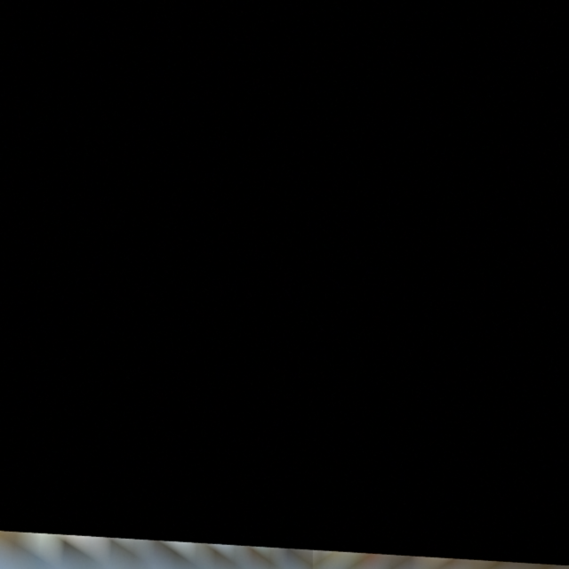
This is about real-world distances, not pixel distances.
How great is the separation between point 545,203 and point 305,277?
76.4 cm

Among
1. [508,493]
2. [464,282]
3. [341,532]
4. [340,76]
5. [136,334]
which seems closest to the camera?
[340,76]

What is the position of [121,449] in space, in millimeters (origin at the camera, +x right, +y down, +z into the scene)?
(-633, 640, 2661)

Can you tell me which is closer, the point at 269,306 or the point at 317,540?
the point at 269,306

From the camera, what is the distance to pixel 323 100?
76.57 inches

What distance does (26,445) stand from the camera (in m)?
2.69

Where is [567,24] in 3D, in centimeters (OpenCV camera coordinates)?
(74.1, -68.0, 179.4)

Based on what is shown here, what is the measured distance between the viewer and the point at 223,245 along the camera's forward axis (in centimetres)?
219.5

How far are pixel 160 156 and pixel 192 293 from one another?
0.48 meters

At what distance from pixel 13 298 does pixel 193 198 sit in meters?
0.76

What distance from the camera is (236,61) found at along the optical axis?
6.277 feet

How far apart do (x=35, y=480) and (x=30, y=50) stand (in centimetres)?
170.9

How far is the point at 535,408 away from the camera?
2398 mm

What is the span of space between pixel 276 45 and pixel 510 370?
4.307 feet

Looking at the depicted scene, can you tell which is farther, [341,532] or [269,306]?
[341,532]

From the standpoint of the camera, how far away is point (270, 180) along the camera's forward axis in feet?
6.81

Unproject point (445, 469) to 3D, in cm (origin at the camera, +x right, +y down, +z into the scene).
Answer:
(60.5, 69.4, 256.9)

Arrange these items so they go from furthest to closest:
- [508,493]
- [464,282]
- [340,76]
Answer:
[508,493] > [464,282] > [340,76]

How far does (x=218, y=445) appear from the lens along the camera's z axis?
8.559 feet

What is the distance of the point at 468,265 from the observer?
2154 millimetres

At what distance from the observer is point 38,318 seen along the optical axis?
2.40 meters

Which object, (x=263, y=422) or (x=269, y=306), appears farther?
(x=263, y=422)

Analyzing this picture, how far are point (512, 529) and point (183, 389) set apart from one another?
1.40 metres
